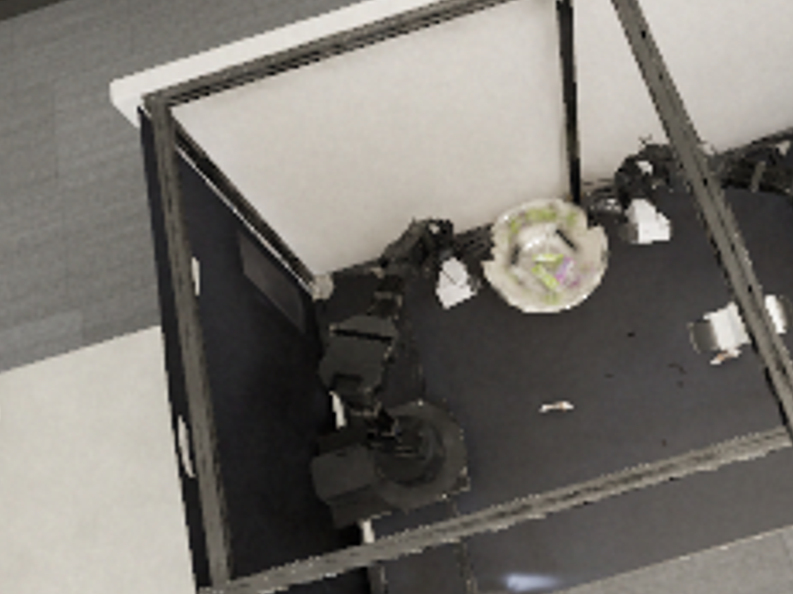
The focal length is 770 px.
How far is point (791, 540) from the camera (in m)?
2.064
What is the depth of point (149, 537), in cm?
156.1
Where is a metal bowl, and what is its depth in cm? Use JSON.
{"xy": [550, 228], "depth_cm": 162.5}
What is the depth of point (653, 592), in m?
2.070
